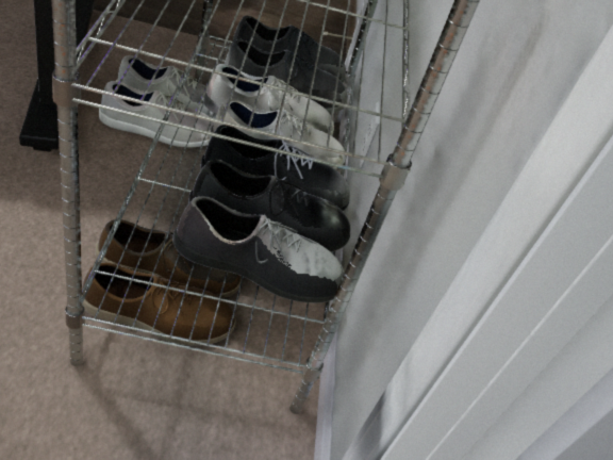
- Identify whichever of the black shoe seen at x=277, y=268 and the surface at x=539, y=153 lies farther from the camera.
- The black shoe seen at x=277, y=268 is more distant.
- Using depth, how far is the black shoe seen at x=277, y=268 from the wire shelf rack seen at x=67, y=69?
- Around 0.502 m, point to point.
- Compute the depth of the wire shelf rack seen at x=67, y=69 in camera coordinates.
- 0.685 m or so.
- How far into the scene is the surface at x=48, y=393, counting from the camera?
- It's roughly 1.059 m from the lens.
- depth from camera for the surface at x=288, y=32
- It's 1.532 m away.
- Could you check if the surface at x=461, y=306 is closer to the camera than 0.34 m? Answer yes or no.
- No
